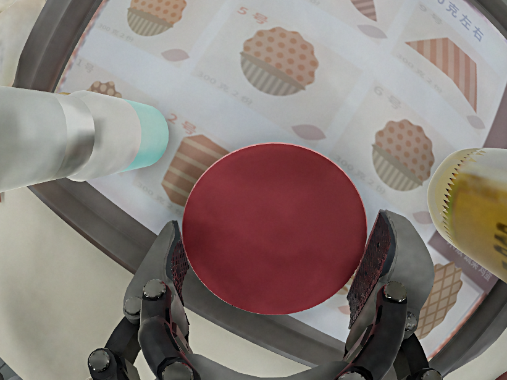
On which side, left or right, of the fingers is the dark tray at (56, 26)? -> left
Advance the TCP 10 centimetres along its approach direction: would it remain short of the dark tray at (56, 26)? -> no
